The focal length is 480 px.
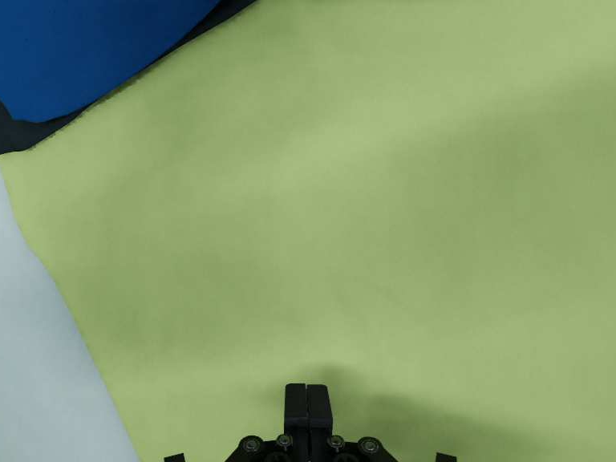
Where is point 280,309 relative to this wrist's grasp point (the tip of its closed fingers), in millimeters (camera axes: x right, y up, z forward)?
(-10, 29, 18)

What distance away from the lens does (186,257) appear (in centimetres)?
20.9

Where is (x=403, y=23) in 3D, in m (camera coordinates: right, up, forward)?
(0.027, 0.059, 0.140)

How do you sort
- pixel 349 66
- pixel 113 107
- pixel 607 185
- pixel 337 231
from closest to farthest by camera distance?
pixel 607 185, pixel 349 66, pixel 337 231, pixel 113 107

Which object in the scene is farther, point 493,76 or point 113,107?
point 113,107

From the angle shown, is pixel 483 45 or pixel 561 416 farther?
pixel 561 416

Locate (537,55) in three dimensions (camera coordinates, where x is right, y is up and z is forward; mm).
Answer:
(59, 45, 128)

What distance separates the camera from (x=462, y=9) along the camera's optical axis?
13.2cm

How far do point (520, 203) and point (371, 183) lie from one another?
4.5 cm

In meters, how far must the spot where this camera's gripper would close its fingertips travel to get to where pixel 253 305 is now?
0.044

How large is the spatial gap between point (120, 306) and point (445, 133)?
181 millimetres

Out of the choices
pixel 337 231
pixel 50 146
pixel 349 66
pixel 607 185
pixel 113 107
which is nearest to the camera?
pixel 607 185

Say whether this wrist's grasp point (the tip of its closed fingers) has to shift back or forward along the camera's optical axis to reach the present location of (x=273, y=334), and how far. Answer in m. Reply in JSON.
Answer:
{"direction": "forward", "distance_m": 0.024}

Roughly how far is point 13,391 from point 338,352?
27.3cm

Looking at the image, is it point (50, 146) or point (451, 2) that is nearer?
point (451, 2)

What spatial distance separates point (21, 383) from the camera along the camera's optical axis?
32.5cm

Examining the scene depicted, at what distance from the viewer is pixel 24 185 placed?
0.247 m

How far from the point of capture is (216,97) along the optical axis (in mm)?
176

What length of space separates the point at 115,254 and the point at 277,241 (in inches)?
3.72

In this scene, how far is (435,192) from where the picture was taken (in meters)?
0.151

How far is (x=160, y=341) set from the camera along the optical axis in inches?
9.29

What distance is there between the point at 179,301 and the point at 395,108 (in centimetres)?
13.2

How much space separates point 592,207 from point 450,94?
0.049m

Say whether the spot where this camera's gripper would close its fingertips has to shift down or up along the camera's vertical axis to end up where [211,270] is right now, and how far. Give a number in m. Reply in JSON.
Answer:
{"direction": "up", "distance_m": 0.044}

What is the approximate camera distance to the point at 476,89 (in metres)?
0.137

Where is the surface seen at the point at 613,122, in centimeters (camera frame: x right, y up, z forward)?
(7.7, 2.7, 12.5)

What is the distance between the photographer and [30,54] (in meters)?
0.205
